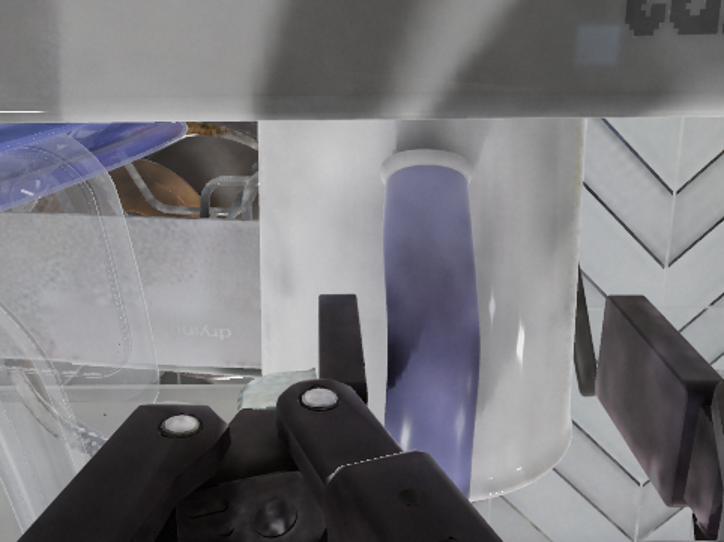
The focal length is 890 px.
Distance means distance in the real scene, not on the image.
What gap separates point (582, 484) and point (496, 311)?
75.7cm

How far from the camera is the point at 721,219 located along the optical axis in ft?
2.64

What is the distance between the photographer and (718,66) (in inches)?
4.87

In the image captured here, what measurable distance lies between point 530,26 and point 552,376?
0.11 metres

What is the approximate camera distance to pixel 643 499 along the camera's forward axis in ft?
2.97

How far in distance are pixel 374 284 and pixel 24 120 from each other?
0.09 m

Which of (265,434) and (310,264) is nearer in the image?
(265,434)

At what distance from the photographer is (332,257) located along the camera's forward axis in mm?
191

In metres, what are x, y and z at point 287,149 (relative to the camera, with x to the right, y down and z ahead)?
(-0.016, -0.026, 0.192)

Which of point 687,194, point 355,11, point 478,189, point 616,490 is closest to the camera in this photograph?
point 355,11

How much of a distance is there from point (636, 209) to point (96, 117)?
732 millimetres

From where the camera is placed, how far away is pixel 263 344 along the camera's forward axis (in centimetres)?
22.5

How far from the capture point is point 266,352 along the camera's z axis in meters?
0.22

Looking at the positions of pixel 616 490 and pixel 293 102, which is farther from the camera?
pixel 616 490

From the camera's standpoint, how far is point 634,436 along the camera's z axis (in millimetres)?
154

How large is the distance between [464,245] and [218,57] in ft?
0.19

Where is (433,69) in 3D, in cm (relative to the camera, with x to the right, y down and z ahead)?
(1.0, -2.8, 12.3)

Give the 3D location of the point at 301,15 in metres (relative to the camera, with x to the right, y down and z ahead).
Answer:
(-0.008, -0.035, 0.120)

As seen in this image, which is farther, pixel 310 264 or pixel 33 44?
pixel 310 264

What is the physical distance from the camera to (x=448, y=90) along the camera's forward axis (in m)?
0.12

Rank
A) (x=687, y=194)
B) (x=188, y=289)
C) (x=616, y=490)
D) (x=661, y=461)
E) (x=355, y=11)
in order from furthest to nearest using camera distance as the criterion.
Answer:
(x=616, y=490), (x=687, y=194), (x=188, y=289), (x=661, y=461), (x=355, y=11)

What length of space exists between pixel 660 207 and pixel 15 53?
0.75 m

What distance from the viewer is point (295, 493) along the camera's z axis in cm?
11.8
